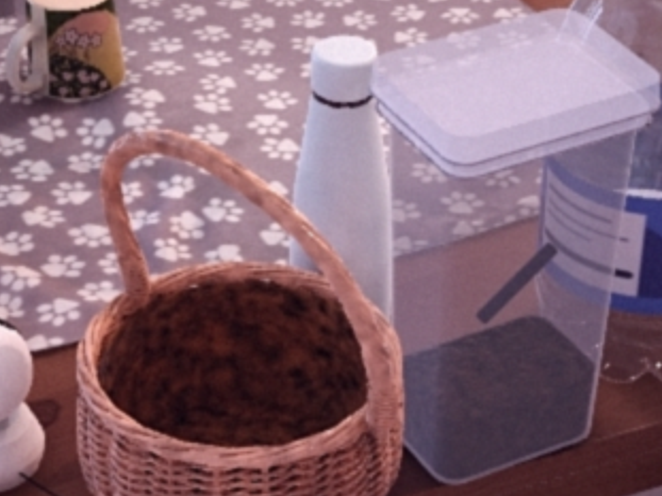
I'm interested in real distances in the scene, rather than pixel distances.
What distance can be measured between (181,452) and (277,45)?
68.8cm

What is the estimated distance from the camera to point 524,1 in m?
1.998

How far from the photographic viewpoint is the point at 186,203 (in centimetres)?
170.2

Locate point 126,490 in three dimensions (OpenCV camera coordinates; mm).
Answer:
(-123, 146, 1331)

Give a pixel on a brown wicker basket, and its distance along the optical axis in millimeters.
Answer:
[226,473], 1303 millimeters

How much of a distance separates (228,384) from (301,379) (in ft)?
0.162

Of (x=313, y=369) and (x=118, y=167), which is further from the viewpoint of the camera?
(x=313, y=369)

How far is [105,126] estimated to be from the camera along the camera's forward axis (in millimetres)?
1793

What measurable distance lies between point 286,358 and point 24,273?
0.244 metres

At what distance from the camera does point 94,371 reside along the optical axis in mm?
1355

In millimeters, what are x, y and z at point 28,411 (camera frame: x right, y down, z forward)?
(-197, 107, 1441)

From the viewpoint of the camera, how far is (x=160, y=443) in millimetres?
1298

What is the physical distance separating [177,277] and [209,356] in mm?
72

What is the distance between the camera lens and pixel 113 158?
1367 mm

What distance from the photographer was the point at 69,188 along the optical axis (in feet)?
5.663

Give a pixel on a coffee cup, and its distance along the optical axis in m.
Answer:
[81, 5], 1.787 m

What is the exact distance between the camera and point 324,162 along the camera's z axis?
1.426 m
